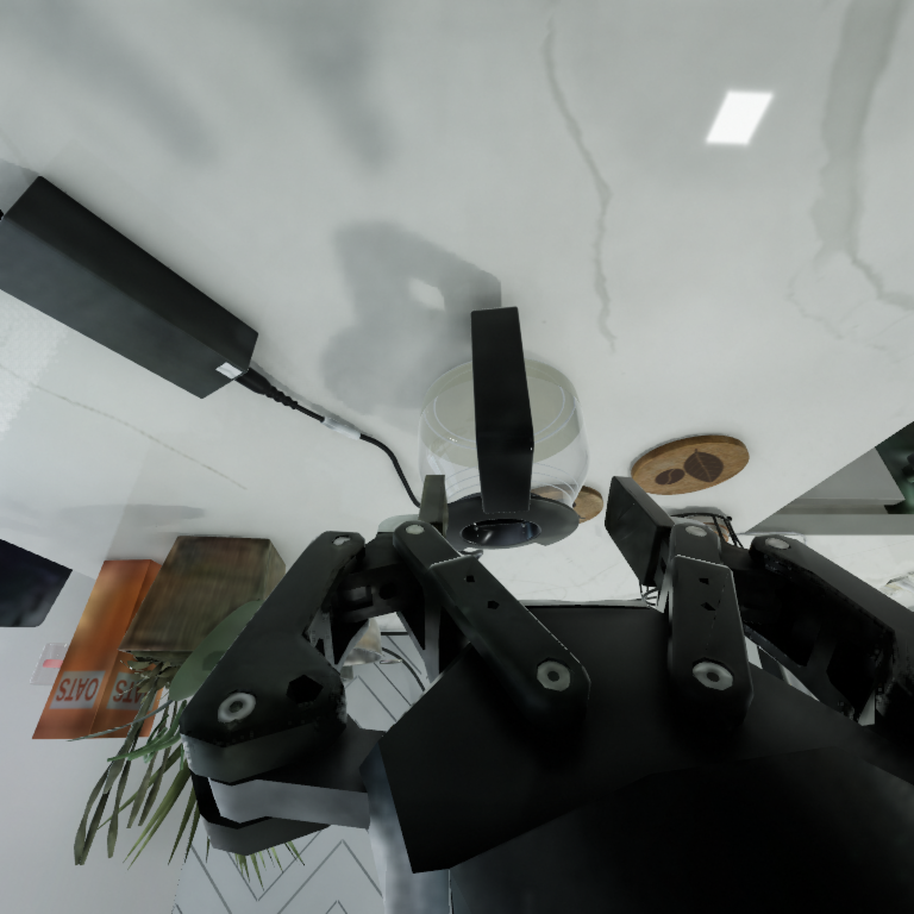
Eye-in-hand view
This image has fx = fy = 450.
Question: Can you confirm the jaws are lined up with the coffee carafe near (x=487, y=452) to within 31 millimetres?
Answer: Yes

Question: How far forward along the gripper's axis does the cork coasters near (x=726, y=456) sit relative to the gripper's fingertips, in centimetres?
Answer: Looks like 20.3 centimetres.

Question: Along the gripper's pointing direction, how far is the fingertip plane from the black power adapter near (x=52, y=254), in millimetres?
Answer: The black power adapter near (x=52, y=254) is 61 millimetres ahead.

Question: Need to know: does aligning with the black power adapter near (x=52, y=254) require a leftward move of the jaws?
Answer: Yes

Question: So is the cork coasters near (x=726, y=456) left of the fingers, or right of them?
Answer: Right, judging by the image.

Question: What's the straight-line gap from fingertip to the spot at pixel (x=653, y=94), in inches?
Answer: Around 6.4 inches, I'd say.

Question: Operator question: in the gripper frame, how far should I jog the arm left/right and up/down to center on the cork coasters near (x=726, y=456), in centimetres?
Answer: To center the cork coasters near (x=726, y=456) on the tool axis, the gripper moves 21.4 centimetres right and 6.6 centimetres down.

